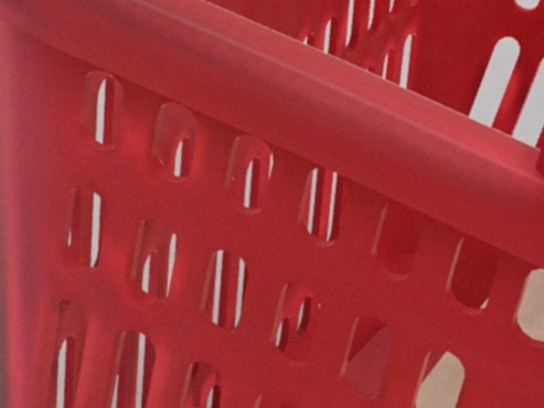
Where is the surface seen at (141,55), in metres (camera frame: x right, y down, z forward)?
(-0.022, -0.025, 0.417)

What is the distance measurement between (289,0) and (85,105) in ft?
0.666

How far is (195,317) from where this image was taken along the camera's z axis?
46.5 cm

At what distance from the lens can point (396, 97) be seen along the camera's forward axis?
1.346ft

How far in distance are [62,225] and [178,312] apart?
27mm

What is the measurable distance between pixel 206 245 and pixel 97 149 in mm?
26

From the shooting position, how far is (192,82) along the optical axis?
0.416 m

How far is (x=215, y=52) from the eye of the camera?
1.352 ft

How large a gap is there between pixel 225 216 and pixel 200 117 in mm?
21

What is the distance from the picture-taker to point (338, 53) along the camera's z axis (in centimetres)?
67.9

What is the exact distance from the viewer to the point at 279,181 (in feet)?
1.431

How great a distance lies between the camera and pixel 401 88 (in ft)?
1.355

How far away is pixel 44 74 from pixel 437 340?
85mm

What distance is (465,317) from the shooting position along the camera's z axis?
436 mm

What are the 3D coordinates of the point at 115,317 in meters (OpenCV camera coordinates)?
(-0.030, 0.022, 0.474)

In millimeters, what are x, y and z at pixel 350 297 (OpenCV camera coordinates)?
(14, 17, 445)

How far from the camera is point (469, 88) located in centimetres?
74.0

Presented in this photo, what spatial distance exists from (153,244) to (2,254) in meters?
0.121
